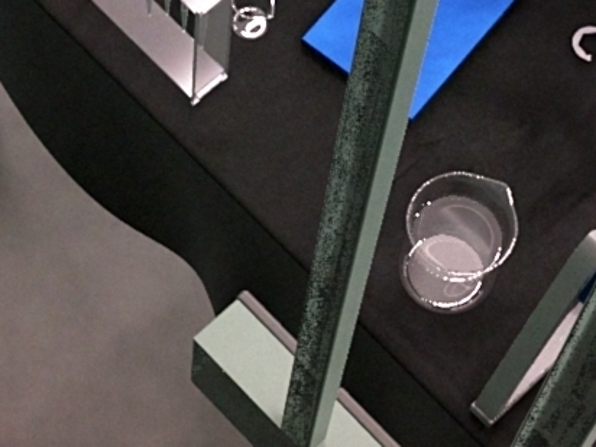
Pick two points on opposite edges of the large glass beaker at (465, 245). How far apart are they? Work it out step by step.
Real size ≈ 8.5 cm
Edge pixels: (408, 231), (507, 256)
Size in pixels = √((507 − 408)² + (256 − 231)²) = 102 px
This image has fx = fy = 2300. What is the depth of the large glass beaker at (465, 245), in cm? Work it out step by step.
Distance from the camera = focal length × real size / size in pixels = 2300 × 8.5 / 102 = 191.7 cm
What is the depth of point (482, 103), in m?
2.113
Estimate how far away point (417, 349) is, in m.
2.004
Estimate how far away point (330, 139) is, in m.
2.090
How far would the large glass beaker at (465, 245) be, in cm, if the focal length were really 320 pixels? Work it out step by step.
Distance from the camera = focal length × real size / size in pixels = 320 × 8.5 / 102 = 26.7 cm
